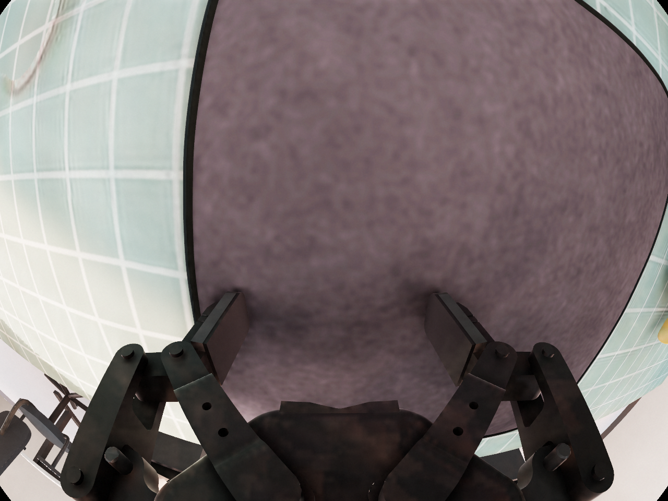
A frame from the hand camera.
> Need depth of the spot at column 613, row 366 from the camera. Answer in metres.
0.167 metres
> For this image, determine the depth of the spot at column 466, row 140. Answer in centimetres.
9.4 centimetres
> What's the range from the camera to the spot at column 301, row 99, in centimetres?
8.9 centimetres
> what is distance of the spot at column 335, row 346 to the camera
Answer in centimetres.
13.2 centimetres
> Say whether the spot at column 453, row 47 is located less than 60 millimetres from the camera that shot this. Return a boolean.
false
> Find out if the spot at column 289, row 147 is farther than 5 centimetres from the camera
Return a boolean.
true
